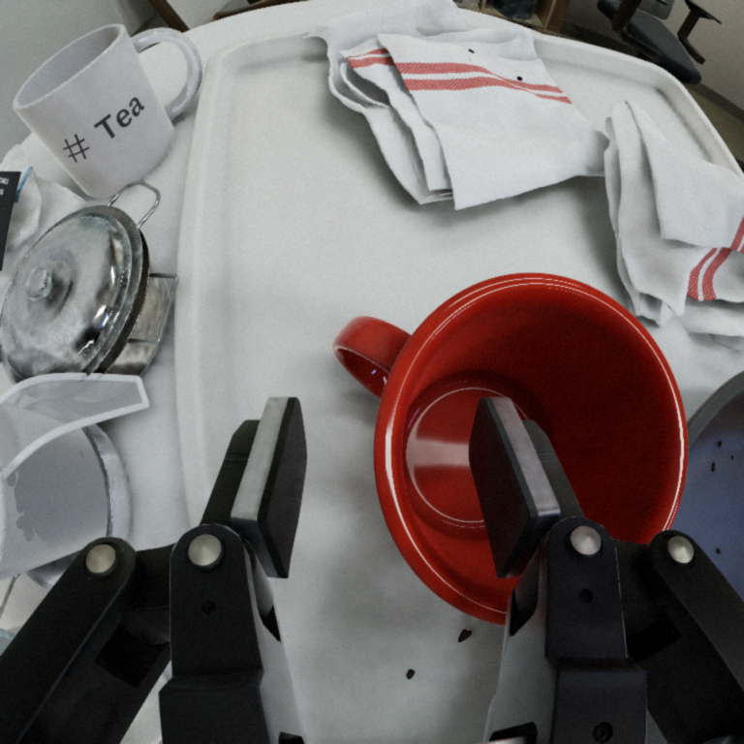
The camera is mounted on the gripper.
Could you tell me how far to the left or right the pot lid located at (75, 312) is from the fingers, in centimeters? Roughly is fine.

left by 13 cm

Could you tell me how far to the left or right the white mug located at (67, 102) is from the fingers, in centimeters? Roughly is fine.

left by 17 cm

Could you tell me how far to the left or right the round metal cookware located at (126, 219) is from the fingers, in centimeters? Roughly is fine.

left by 12 cm

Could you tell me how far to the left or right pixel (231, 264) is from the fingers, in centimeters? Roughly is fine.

left by 8 cm

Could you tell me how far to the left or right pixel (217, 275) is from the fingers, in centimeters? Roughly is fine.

left by 8 cm

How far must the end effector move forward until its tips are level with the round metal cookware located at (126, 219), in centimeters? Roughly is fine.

9 cm

